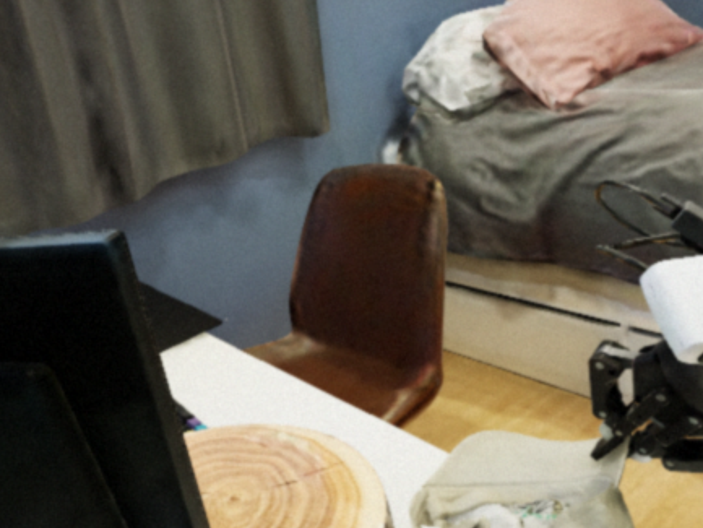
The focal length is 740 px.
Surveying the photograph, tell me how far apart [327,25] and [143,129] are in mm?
726

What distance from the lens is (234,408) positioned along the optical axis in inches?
39.89

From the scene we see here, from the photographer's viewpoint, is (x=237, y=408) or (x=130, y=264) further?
(x=237, y=408)

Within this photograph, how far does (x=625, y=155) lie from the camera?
194.3 cm

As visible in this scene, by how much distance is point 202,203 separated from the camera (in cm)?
196.3

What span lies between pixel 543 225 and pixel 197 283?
0.94m

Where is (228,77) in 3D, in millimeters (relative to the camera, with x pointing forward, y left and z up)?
(1852, 312, 467)

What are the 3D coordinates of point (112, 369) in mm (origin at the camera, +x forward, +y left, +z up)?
(401, 135, -60)

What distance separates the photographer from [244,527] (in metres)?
0.68

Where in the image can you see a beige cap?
(538, 512)

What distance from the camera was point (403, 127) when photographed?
2505mm

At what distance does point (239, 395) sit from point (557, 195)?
127.7 cm

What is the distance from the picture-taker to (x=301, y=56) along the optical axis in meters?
2.03

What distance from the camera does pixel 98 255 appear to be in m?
0.37

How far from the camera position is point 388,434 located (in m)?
0.92

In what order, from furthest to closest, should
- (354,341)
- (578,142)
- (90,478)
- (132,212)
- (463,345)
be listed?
(463,345) → (578,142) → (132,212) → (354,341) → (90,478)

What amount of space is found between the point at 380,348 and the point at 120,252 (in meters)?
1.29

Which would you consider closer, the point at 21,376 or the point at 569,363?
the point at 21,376
